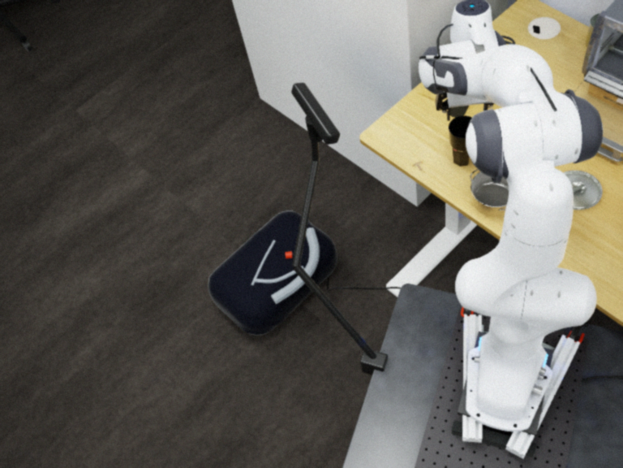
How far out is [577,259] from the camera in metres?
1.77

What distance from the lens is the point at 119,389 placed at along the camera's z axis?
2.68 m

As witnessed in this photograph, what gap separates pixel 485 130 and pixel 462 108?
0.91m

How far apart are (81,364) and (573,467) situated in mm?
1822

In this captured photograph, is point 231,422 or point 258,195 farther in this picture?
point 258,195

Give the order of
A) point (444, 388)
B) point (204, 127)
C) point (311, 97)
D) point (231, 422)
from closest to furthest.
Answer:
point (311, 97) < point (444, 388) < point (231, 422) < point (204, 127)

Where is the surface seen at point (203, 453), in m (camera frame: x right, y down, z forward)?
(-0.364, 0.737, 2.505)

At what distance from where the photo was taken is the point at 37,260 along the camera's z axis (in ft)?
9.98

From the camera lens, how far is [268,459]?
246.3 cm

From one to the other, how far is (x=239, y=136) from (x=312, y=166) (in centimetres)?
163.6

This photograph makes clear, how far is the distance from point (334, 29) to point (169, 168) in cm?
107.6

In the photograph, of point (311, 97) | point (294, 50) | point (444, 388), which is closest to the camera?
point (311, 97)

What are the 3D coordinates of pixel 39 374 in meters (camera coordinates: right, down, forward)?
(-1.006, 0.520, 2.756)

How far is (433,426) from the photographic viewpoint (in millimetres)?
1687

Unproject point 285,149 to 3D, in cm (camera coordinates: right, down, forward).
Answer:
(-10.9, -36.1, 317.6)

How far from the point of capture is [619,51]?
1.98 m

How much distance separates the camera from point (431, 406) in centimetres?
172.7

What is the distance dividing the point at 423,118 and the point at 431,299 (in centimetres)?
52.5

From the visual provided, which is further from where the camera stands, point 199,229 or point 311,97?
point 199,229

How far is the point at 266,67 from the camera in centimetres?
308.3

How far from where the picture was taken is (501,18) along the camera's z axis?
88.45 inches

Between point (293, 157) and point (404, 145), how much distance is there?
3.811 feet

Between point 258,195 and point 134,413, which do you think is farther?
point 258,195
